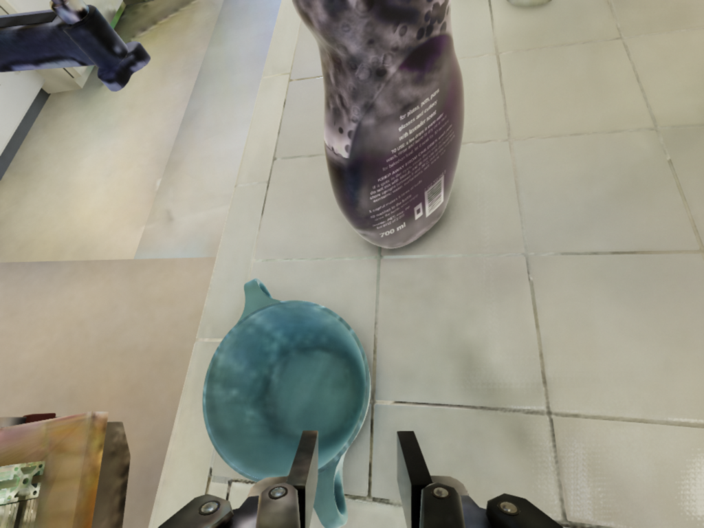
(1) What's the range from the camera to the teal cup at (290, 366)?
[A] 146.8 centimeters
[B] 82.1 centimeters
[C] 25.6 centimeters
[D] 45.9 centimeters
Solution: [C] 25.6 centimeters
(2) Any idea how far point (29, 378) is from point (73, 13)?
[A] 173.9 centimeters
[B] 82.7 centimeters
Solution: [A] 173.9 centimeters
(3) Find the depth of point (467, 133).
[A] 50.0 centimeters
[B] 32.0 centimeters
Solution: [B] 32.0 centimeters
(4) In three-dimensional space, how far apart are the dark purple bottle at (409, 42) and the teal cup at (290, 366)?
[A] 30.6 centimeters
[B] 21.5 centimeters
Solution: [B] 21.5 centimeters
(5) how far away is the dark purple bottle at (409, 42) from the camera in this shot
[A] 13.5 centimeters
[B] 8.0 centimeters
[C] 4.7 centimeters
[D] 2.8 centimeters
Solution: [A] 13.5 centimeters
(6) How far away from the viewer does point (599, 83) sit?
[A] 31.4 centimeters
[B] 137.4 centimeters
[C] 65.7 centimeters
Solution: [A] 31.4 centimeters
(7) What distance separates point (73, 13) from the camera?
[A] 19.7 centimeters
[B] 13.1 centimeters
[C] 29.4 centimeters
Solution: [A] 19.7 centimeters
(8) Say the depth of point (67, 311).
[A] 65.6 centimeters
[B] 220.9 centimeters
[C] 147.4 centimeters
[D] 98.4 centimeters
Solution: [C] 147.4 centimeters
